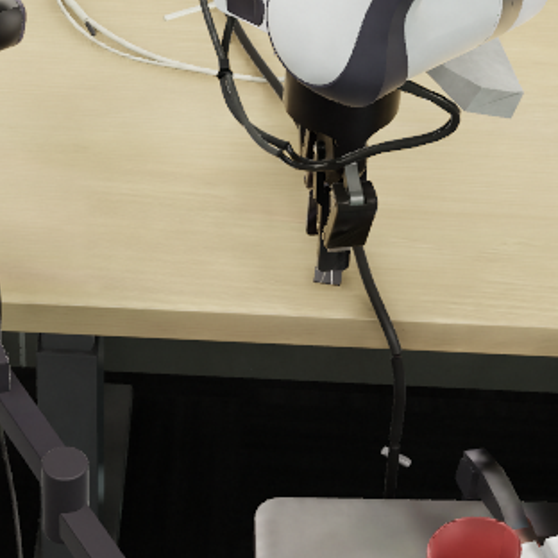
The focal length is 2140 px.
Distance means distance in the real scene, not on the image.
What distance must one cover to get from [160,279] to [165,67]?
9.89 inches

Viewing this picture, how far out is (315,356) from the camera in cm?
256.8

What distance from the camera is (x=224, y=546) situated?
238.9 centimetres

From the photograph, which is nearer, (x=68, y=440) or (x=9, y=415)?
(x=9, y=415)

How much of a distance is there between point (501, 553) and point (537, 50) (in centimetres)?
53.3

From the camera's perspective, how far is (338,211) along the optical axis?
138.6 centimetres

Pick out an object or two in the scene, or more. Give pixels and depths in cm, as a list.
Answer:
- black cable (390, 476): 153.4 cm

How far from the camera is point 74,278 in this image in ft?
4.943

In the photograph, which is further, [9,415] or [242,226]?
[242,226]

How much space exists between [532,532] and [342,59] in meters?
0.401

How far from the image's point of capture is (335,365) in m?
2.577

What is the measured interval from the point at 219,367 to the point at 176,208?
1024 millimetres

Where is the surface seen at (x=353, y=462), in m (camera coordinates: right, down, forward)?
(0.087, 0.214, 2.497)

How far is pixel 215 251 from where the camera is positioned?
153.6 cm

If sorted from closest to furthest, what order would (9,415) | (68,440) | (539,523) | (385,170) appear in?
(9,415)
(539,523)
(385,170)
(68,440)

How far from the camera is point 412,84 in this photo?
125.6 centimetres

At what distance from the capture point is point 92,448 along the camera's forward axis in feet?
7.013

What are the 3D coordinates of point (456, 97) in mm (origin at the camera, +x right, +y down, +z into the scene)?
(112, -114, 1354)
